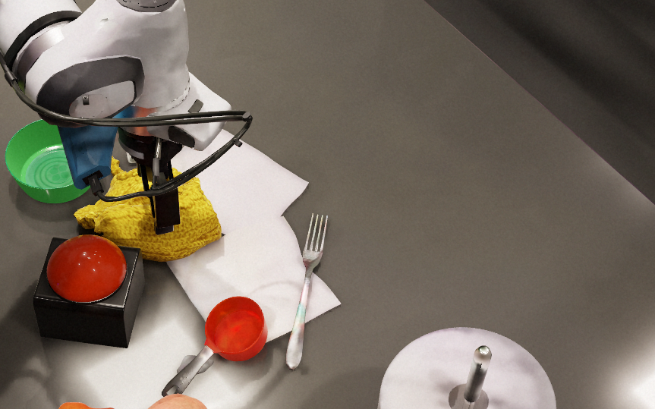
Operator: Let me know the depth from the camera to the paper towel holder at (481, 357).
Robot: 3.6 ft
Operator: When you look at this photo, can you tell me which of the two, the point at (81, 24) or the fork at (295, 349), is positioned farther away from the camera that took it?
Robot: the fork at (295, 349)
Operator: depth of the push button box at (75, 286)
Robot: 4.6 ft
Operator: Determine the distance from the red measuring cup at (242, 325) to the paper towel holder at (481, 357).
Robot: 1.4 ft
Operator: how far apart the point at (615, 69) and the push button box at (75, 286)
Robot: 6.6 ft
